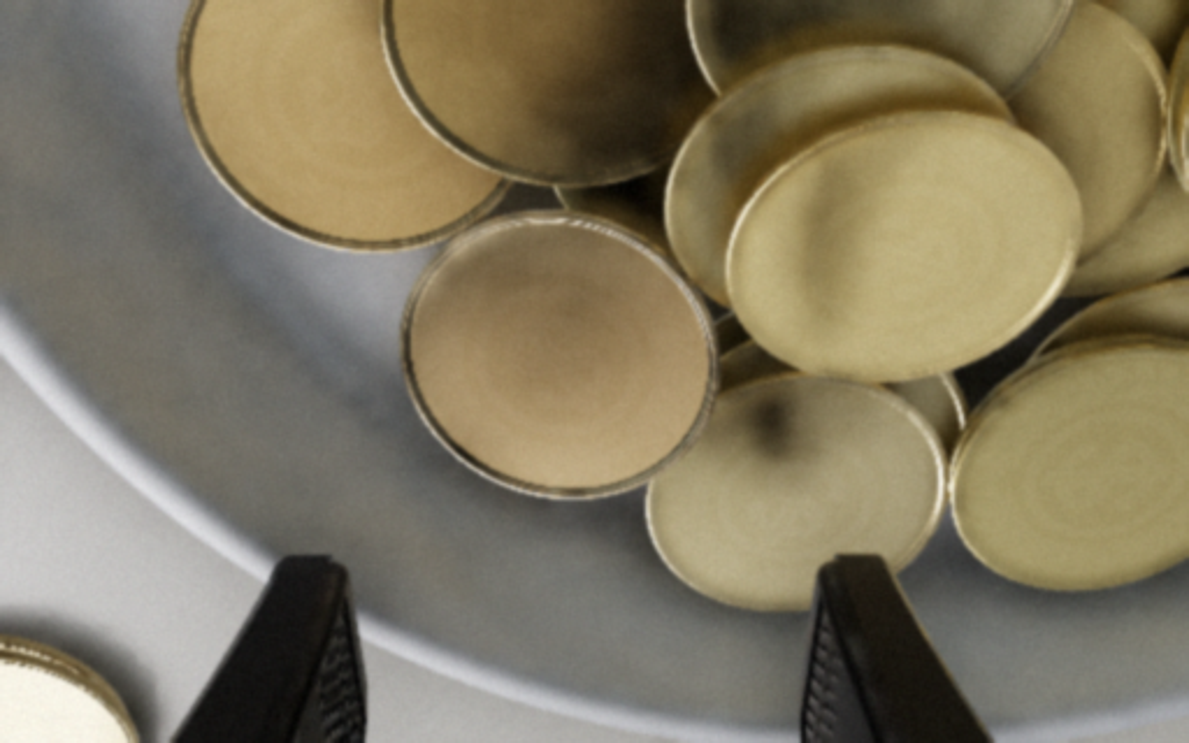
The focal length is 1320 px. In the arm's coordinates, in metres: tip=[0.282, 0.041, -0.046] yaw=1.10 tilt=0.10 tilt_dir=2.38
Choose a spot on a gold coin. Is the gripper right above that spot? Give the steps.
Gold coin: pixel (865, 286)
Spot straight below the gripper: (580, 485)
Offset right in the image ≈ 0.028 m
Offset up in the image ≈ 0.025 m
Image right, in the arm's axes = (cos(yaw), sin(yaw)) = (cos(1.10), sin(1.10)) = (0.454, 0.891)
Image up, in the arm's axes = (-sin(yaw), cos(yaw)) = (-0.891, 0.454)
Move = offset right * image right + offset up * image up = 0.028 * (0.454, 0.891) + 0.025 * (-0.891, 0.454) = (-0.010, 0.036) m
Goal = tip + move = (0.282, 0.041) + (-0.010, 0.036) = (0.272, 0.077) m
Distance to move = sqrt((-0.010)^2 + 0.036^2) = 0.037 m
Lined up (within 0.02 m)? 0.037 >= 0.02, so no
